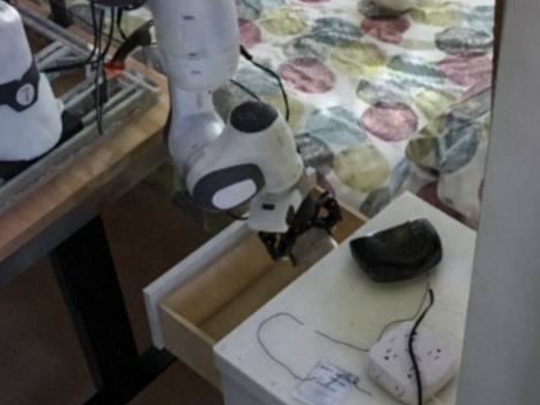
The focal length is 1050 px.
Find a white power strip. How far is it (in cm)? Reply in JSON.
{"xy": [392, 357], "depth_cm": 151.2}
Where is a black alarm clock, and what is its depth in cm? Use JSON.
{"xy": [406, 243], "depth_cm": 164.0}
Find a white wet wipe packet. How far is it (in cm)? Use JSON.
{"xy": [315, 398], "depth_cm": 151.2}
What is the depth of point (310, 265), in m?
1.814
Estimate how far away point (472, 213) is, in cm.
185.4
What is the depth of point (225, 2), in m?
1.332
